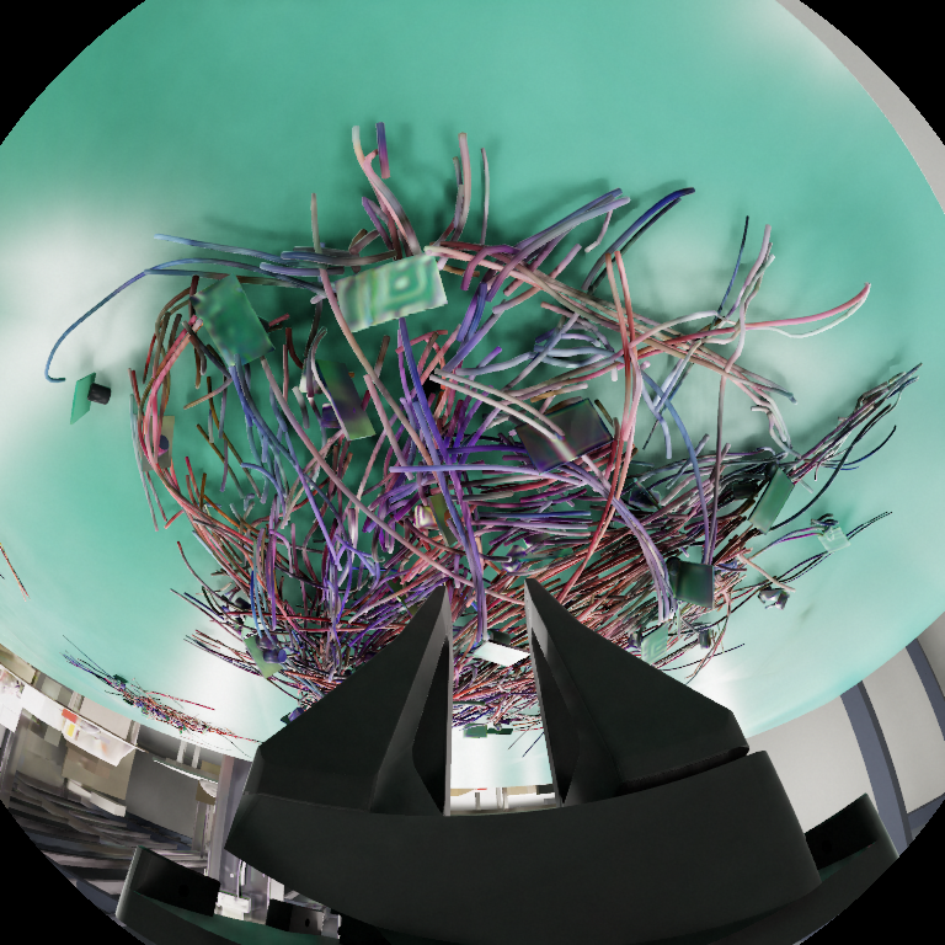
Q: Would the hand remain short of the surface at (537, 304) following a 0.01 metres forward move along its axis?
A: yes
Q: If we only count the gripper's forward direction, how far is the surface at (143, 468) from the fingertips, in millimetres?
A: 8 millimetres
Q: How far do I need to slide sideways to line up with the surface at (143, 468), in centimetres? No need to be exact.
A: 12 centimetres to the left
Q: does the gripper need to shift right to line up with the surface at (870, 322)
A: yes
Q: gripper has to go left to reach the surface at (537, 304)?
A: no
